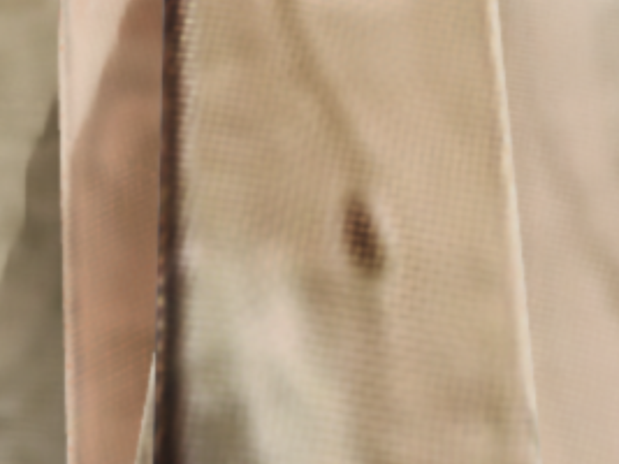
Which sits further from the lens, the spot at pixel (457, 31) or the spot at pixel (126, 89)? It would be the spot at pixel (126, 89).
depth of the spot at pixel (615, 126)
In m, please. 0.206m, roughly.
Distance of the spot at pixel (49, 418) from the lens? In m, please. It's about 0.236m away.
Depth-wise, which is further back, the spot at pixel (348, 432) or the spot at pixel (548, 314)? The spot at pixel (548, 314), by depth.
Give me the direct distance from the spot at pixel (615, 126) to the spot at pixel (599, 61). In m, please. The distance is about 0.012m.
Give me the depth of the spot at pixel (599, 61). In m, please. The depth is 0.210m.
